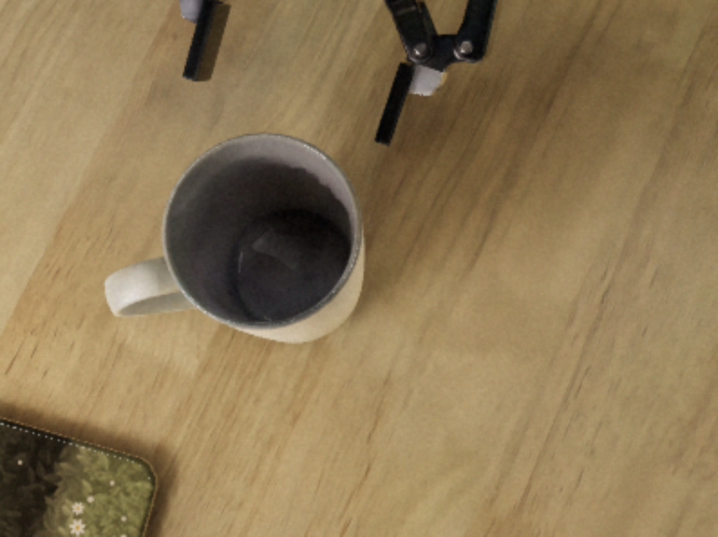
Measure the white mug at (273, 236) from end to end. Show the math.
Physical size ≈ 8.5 cm
Edges: (163, 219), (363, 250)
Apparent size = √((363 - 163)² + (250 - 219)²) = 202 px
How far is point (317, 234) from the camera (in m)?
0.673
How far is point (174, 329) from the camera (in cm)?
68.6
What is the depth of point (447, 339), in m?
0.661
